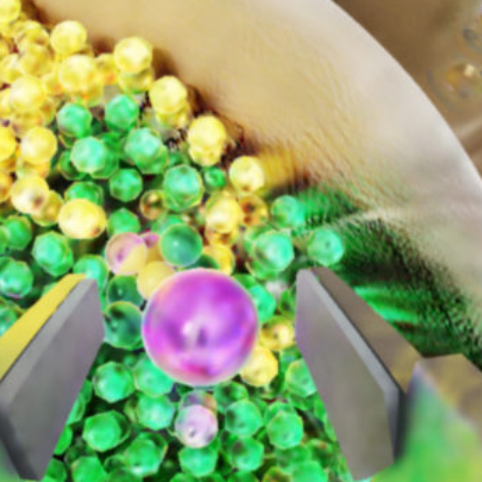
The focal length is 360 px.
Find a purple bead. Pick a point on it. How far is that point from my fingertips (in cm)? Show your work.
Where the fingertips would meet: at (197, 305), depth: about 7.7 cm
Purple bead: at (190, 342), depth: about 7.7 cm
Ahead = object depth - fingertip depth = 7.7 - 7.7 = 0.0 cm
Right of the fingertips: about -0.1 cm
Down from the fingertips: about 0.8 cm
Distance = sqrt(ahead^2 + right^2 + down^2) = sqrt(0.0^2 + (-0.1)^2 + 0.8^2) = 0.8 cm
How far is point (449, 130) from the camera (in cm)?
6.6
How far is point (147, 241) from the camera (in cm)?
12.1
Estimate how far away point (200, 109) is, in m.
0.13
